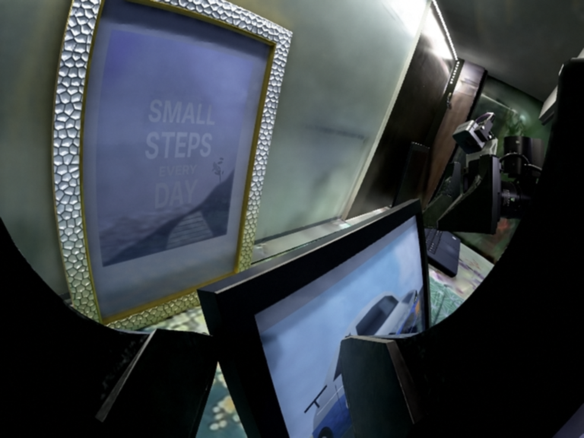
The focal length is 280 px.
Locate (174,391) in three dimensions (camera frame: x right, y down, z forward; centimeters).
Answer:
(-3.2, 4.8, 6.3)

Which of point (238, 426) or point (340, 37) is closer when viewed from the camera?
point (238, 426)

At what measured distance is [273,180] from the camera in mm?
443

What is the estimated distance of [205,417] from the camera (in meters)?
0.213

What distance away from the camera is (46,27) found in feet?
0.394

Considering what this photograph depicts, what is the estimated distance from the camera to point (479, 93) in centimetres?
80.9

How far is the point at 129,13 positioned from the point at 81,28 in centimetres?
4.4

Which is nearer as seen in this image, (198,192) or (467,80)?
(198,192)

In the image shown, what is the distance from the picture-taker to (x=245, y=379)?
0.105 meters

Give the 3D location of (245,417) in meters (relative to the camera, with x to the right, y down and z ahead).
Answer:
(-0.022, 0.094, 0.110)

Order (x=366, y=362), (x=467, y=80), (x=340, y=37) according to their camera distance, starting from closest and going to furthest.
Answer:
(x=366, y=362) → (x=340, y=37) → (x=467, y=80)

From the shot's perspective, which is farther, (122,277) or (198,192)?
(198,192)

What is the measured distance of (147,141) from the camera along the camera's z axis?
22.0 centimetres

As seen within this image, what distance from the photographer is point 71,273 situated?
0.190 m

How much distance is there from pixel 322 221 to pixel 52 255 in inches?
21.60

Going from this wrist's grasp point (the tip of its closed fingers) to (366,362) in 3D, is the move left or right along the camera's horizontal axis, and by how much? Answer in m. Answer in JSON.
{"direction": "right", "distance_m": 0.026}

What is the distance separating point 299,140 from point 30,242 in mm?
394

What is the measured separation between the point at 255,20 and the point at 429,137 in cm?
91.0

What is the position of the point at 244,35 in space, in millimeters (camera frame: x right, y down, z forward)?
(-50, -192, 250)

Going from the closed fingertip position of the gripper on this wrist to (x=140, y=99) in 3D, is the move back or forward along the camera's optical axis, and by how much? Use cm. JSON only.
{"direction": "forward", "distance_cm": 9.3}

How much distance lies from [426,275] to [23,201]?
0.466 metres

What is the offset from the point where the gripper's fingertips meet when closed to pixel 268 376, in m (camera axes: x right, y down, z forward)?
(-0.004, 0.026, 0.010)

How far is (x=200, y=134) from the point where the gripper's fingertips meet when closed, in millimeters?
220

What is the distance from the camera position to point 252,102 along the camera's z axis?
29.7 cm

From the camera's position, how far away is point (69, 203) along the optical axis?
174 mm

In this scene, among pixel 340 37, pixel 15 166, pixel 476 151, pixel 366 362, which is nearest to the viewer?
pixel 366 362

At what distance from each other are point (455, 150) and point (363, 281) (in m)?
0.950
